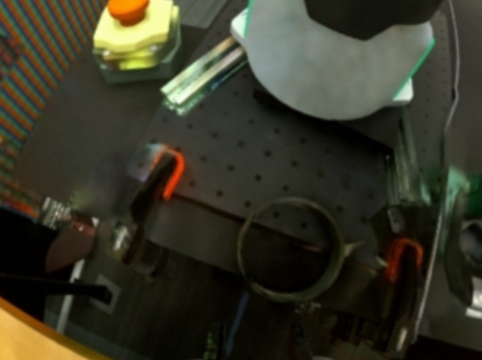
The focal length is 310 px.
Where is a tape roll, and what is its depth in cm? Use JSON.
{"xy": [333, 233], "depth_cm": 23.7}
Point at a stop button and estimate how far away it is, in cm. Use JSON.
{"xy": [140, 18], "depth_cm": 23.4}
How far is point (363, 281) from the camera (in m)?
0.262
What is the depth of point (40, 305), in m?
0.909
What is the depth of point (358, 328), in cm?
28.6
